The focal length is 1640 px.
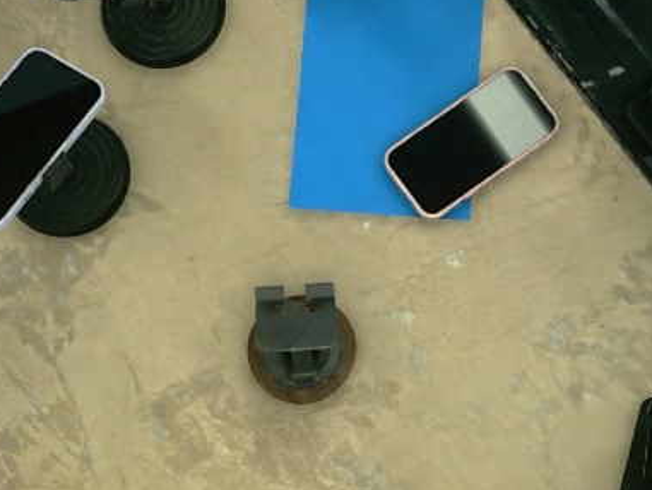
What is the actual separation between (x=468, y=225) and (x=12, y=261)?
15.94 inches

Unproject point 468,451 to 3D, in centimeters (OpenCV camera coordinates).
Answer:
(12.2, 17.7, 141.6)

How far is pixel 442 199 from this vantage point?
4.727 feet

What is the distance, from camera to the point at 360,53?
58.44 inches

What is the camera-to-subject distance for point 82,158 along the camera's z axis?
1.456 metres

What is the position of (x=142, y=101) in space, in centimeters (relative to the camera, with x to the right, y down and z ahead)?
(-16.6, -12.9, 148.5)

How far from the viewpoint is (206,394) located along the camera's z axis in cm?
143.3

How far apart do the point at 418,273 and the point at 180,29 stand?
0.306m

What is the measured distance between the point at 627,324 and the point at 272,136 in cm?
35.4

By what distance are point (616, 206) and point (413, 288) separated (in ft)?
0.638

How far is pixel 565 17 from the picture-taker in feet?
4.859

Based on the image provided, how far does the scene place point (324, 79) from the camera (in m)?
1.481

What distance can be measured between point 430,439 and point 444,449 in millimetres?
15

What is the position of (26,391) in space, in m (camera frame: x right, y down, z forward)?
(-0.261, 0.128, 1.439)

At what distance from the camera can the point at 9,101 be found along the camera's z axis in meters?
1.263

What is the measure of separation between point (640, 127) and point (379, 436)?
13.85 inches

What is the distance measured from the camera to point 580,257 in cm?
144.4

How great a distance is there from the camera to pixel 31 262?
1461 mm
